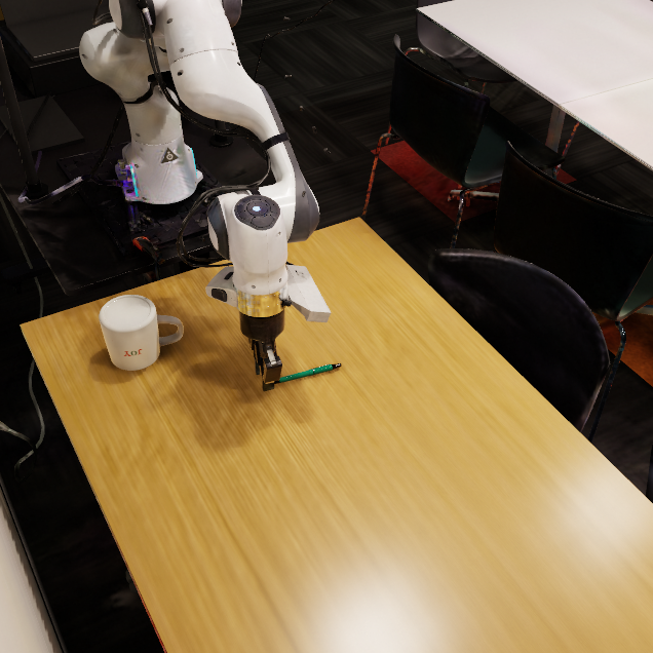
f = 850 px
distance camera the white table near (624,34)
Measure in feet. Number only. -> 9.0
What's the camera's distance to the white mug near (137,316)? Measure in feet. Number only. -> 4.9
Report the depth value at the chair near (555,213). Measure in feet. Number only. -> 6.7
Which sits further from the lens, the point at (338,517) or the point at (562,355)? -> point at (562,355)
Find out if the point at (125,234) is farther than 10 feet from the camera
Answer yes or no. -> No
Where along the depth axis is the point at (125,72), counting from the camera? Measure in feet. Number only. -> 5.6
Next: the point at (201,124) or the point at (112,167), which is closer to the camera? -> point at (201,124)
